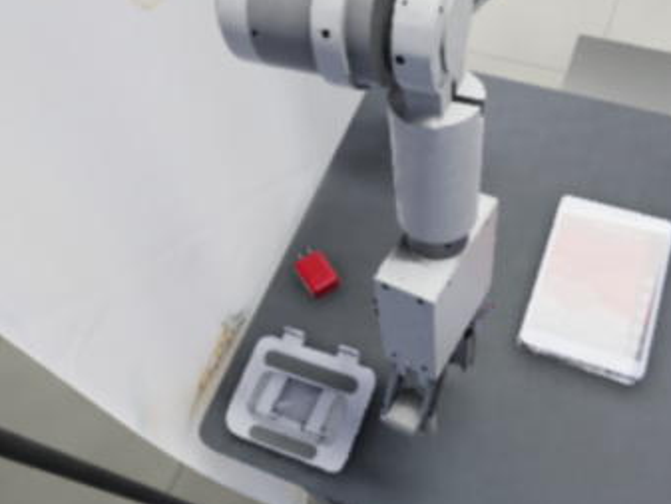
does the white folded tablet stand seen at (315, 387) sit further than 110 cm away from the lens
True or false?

False

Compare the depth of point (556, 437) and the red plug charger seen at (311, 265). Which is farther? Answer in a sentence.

Of the pair point (556, 437) and the red plug charger seen at (311, 265), the one farther out is the red plug charger seen at (311, 265).

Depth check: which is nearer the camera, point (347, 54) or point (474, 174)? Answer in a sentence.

Comparing point (347, 54) with point (474, 174), the nearer to the camera is point (347, 54).

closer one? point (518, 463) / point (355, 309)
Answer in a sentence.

Measured from the camera, the closer of point (518, 463) and point (355, 309) is point (518, 463).

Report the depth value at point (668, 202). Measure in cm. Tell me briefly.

The camera sees point (668, 202) at a depth of 75.6 cm.

